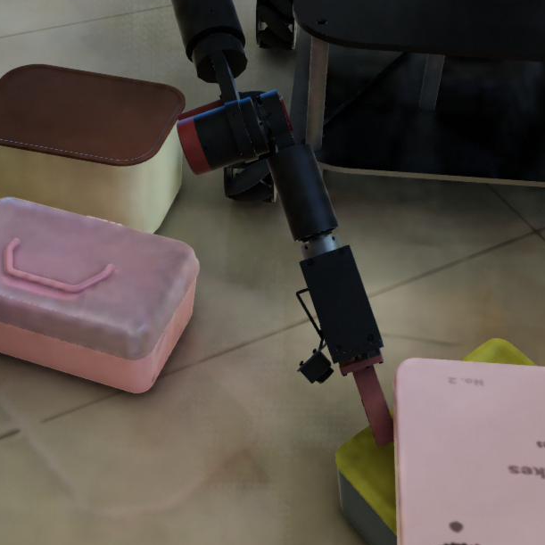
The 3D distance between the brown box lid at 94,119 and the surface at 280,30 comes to 429 millimeters.
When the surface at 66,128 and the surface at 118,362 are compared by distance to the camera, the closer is the surface at 118,362.
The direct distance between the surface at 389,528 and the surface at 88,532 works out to 284 millimeters.
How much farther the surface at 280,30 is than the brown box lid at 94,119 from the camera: 291 millimeters.
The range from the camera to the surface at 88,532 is 764 millimeters.
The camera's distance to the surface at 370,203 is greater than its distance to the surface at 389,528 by 406 millimeters.
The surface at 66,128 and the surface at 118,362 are 315 millimeters apart.
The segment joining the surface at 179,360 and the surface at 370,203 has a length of 364 millimeters.
